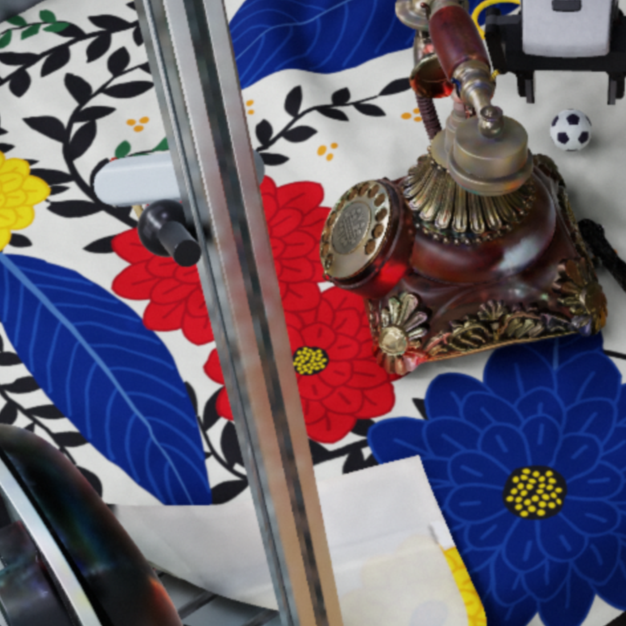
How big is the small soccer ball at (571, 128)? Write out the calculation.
True size ≈ 3.6 cm
Endpoints: (571, 109), (571, 151)
Apparent size = 151 − 109 = 42 px
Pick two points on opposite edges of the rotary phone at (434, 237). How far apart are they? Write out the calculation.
True size ≈ 21.7 cm
Endpoints: (322, 278), (565, 190)
Apparent size = √((565 − 322)² + (278 − 190)²) = 258 px
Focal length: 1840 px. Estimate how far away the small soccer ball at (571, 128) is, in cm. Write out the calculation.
Depth = focal length × true size / apparent size = 1840 × 3.6 / 42 = 157.7 cm
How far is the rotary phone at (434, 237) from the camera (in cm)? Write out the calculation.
Depth = focal length × true size / apparent size = 1840 × 21.7 / 258 = 154.8 cm
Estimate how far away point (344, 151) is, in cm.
158.6
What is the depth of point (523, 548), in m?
1.316
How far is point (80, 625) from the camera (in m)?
1.040
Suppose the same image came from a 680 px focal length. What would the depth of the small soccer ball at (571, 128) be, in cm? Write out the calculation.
Depth = focal length × true size / apparent size = 680 × 3.6 / 42 = 58.3 cm
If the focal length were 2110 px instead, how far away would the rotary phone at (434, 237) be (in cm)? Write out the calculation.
Depth = focal length × true size / apparent size = 2110 × 21.7 / 258 = 177.5 cm
